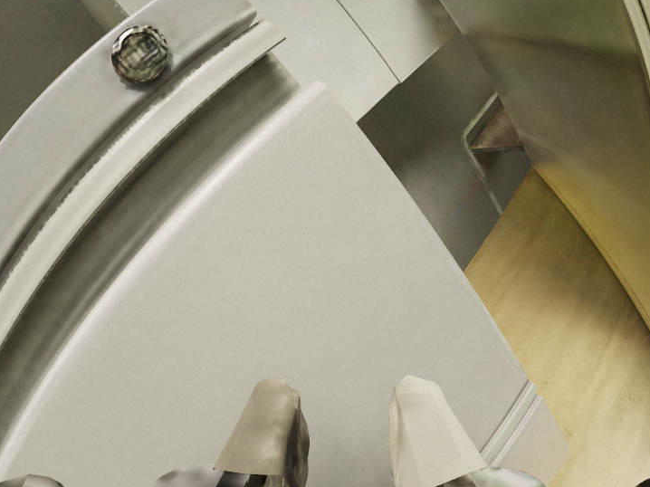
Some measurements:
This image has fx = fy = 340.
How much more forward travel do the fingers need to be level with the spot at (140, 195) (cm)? 3.9 cm.
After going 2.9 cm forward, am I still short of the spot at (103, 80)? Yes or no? No.
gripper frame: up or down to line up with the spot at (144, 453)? Down.
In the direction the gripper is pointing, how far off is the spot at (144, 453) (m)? 0.026 m.
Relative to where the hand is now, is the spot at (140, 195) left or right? Left.
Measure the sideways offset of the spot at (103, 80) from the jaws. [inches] Left 3.2 in.
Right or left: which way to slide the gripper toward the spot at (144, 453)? Left.
